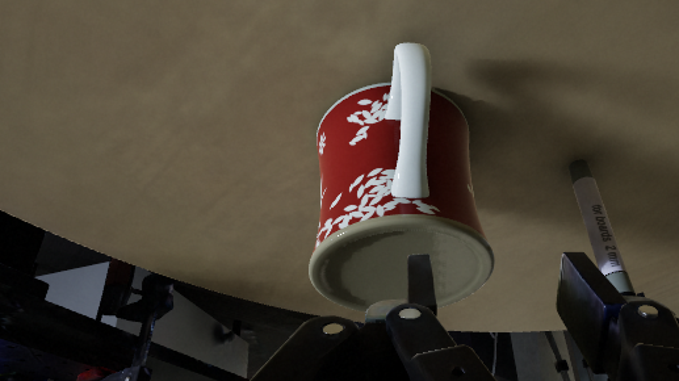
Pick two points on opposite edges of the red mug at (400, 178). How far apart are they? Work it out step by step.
Actual span ~ 8.1 cm
Edge pixels: (320, 195), (469, 165)
Span in the image = sqrt((469 - 320)**2 + (195 - 165)**2) = 152 px
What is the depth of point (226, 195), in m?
0.343
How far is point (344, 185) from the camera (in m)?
0.247
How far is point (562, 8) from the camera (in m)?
0.240
